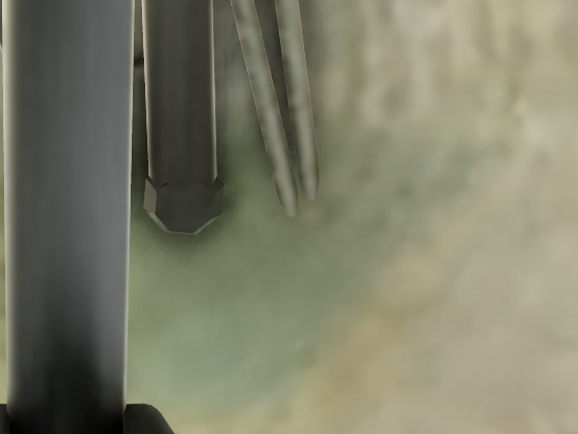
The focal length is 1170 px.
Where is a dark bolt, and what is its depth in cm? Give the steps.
Location: (179, 62)
Opposite edges: (144, 68), (214, 67)
Size in pixels = √((214 − 144)² + (68 − 67)²) = 70 px
Real size ≈ 1.6 cm
Distance from the camera = focal length × real size / size in pixels = 1170 × 1.6 / 70 = 26.7 cm
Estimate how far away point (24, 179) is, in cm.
9.8
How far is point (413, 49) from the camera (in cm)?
26.9
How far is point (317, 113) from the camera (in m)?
0.280
